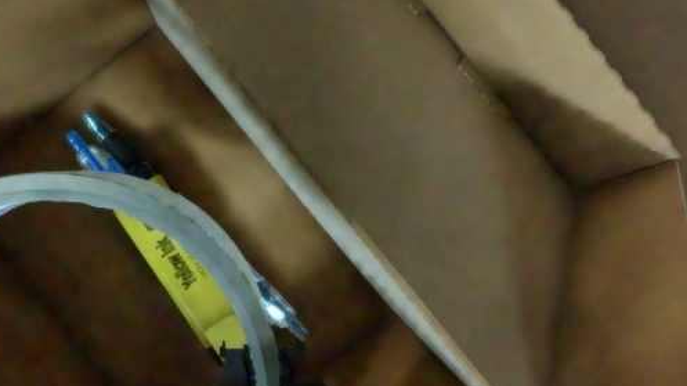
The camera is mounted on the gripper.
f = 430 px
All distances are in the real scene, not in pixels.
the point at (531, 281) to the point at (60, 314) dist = 200 millimetres.
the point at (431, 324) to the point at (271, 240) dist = 103 millimetres.
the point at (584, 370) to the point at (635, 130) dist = 108 millimetres.
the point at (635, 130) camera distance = 208 millimetres.
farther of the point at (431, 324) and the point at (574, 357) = The point at (574, 357).
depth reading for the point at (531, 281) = 168 millimetres.
